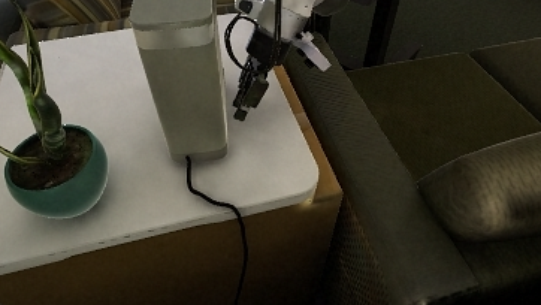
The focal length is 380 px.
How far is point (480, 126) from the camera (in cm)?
106.0
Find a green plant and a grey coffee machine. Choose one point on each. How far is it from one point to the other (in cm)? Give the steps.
Green plant: at (60, 166), depth ≈ 58.4 cm
Grey coffee machine: at (186, 87), depth ≈ 56.7 cm
Gap across the image ≈ 22.8 cm
Depth gap = 58.4 − 56.7 = 1.7 cm
Distance = √(gap across the image² + depth gap²) = √(22.8² + 1.7²) = 22.9 cm
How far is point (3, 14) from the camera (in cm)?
145.5
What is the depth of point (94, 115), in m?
0.785
